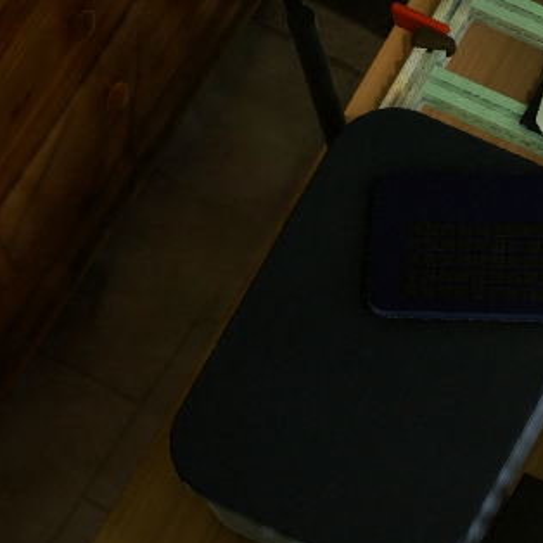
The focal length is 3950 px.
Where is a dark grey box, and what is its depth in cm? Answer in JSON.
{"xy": [315, 467], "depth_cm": 434.9}
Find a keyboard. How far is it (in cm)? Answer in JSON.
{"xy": [441, 249], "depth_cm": 440.4}
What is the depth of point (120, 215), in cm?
547.0
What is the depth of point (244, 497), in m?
4.345
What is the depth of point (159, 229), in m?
5.502
